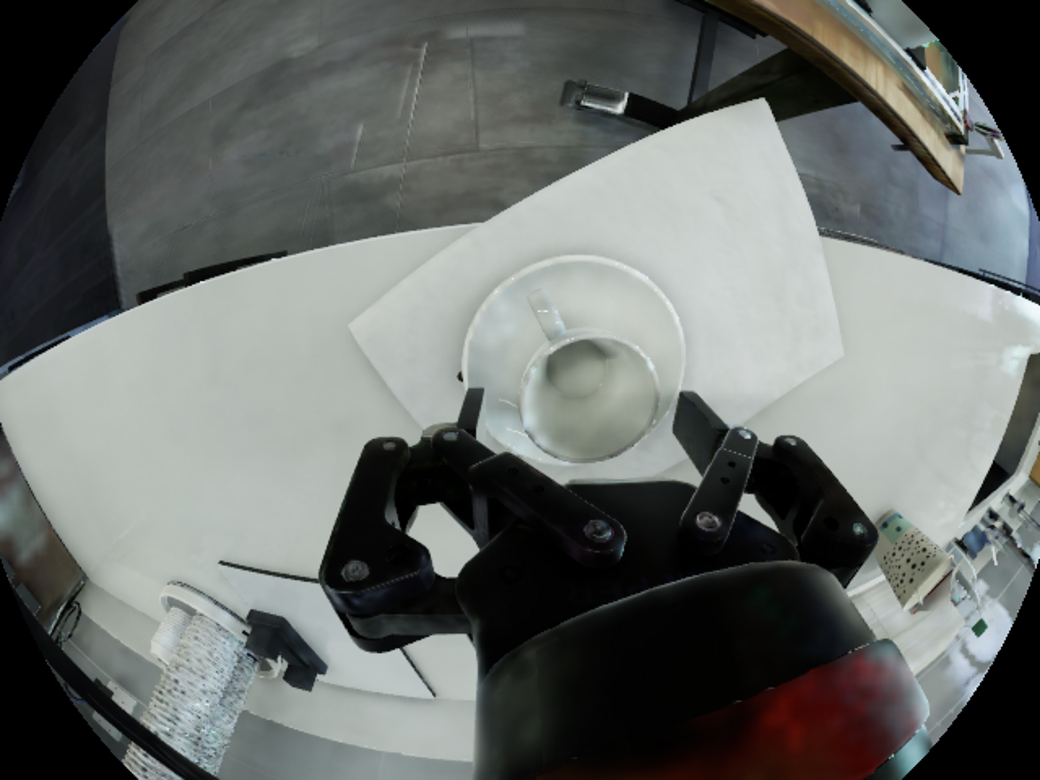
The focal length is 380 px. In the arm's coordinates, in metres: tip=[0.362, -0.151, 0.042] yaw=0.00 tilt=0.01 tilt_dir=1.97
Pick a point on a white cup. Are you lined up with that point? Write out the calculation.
White cup: at (590, 376)
Where the gripper would land: (570, 371)
Gap right in the image ~ 0.011 m
Gap up in the image ~ -0.002 m
Image right, in the arm's axes = (cos(yaw), sin(yaw)) = (cos(0.00), sin(0.00)) = (1.000, 0.000)
Image up, in the arm's axes = (-sin(yaw), cos(yaw)) = (0.000, 1.000)
Move = gap right * image right + gap up * image up = 0.011 * (1.000, 0.000) + (-0.002) * (0.000, 1.000) = (0.011, -0.002) m
Target = tip + move = (0.362, -0.151) + (0.011, -0.002) = (0.373, -0.153) m
Length of the move = sqrt(0.011**2 + (-0.002)**2) = 0.011 m
Lined up (within 0.02 m)? 0.011 < 0.02, so yes
